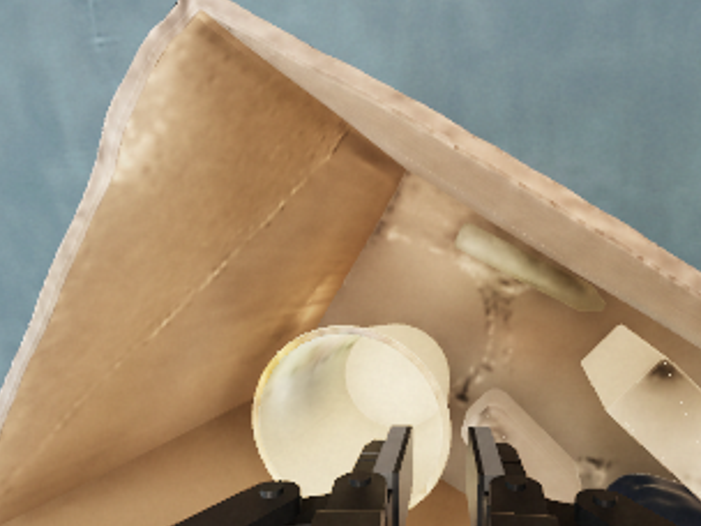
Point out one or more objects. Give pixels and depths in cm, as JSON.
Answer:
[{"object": "stick", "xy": [540, 268], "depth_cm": 20.8}, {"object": "rectangular block", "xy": [672, 400], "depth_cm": 13.8}]

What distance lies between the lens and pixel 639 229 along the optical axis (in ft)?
0.69

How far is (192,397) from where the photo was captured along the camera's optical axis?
184 millimetres

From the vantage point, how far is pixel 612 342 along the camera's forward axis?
7.67 inches

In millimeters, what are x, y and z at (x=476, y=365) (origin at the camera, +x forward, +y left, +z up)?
(230, -63, -50)

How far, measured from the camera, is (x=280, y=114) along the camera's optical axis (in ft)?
0.45

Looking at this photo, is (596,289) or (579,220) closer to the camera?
(579,220)

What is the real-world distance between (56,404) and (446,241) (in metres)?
0.16

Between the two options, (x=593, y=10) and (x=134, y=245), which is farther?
(x=593, y=10)

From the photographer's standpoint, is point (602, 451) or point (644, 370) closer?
point (644, 370)

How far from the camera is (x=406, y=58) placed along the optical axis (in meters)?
0.24

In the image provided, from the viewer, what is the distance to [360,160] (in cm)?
19.0

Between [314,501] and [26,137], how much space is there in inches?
11.14

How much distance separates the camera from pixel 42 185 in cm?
31.3

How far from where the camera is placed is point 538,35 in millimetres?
224

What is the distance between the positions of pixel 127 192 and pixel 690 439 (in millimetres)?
168

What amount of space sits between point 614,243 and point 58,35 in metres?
0.31

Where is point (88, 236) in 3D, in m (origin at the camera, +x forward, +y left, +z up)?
(0.111, 0.049, 0.004)
